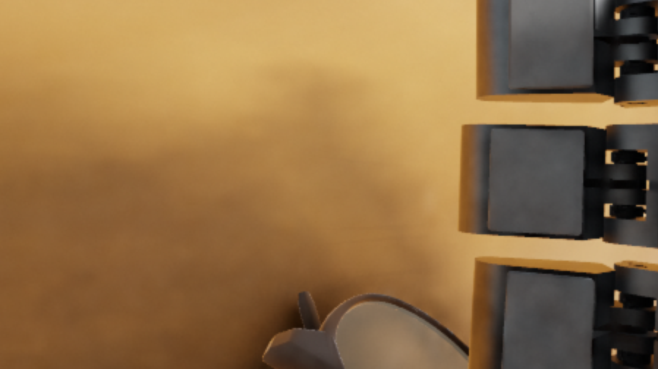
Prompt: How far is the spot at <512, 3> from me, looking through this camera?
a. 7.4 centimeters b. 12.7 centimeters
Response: b. 12.7 centimeters

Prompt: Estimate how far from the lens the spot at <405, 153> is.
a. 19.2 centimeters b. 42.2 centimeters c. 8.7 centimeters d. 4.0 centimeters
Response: a. 19.2 centimeters

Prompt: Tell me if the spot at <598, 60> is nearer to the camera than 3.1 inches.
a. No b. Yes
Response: a. No

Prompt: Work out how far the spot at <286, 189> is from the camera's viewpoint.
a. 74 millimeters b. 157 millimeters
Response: b. 157 millimeters

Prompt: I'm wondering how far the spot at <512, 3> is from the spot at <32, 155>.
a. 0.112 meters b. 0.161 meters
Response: a. 0.112 meters

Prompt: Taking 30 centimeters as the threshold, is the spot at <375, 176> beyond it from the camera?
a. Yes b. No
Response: b. No

